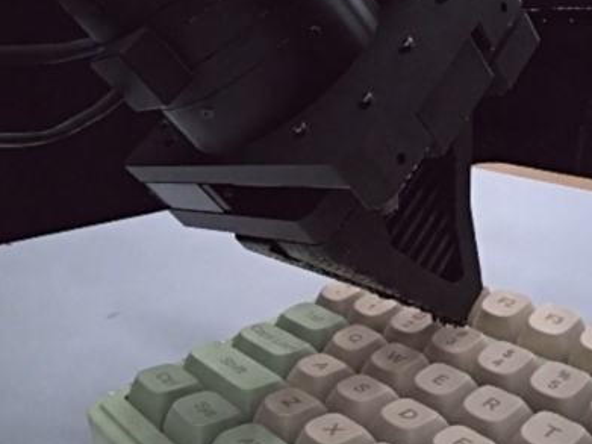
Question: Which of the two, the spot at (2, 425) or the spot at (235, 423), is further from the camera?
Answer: the spot at (2, 425)

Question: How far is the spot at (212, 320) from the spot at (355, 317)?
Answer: 10.2 cm

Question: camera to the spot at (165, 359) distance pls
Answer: 29.3 cm

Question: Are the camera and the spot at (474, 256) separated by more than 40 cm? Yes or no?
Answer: no

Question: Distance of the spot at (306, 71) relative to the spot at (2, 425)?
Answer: 18.5 cm

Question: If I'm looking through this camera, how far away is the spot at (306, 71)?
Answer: 14.3 cm

